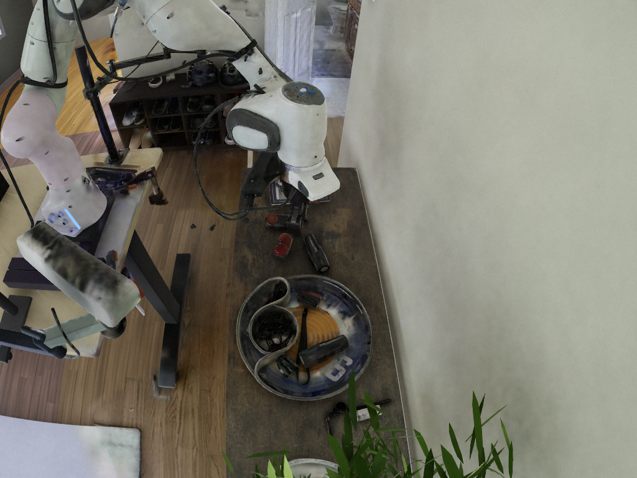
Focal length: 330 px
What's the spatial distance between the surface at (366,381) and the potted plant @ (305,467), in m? 0.268
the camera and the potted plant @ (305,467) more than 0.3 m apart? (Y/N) Y
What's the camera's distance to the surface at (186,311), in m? 1.482
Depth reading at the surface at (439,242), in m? 0.505
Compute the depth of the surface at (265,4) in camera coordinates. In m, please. 1.708
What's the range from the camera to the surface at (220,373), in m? 1.322
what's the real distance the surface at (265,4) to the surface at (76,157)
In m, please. 1.694
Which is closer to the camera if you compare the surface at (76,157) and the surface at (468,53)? surface at (468,53)
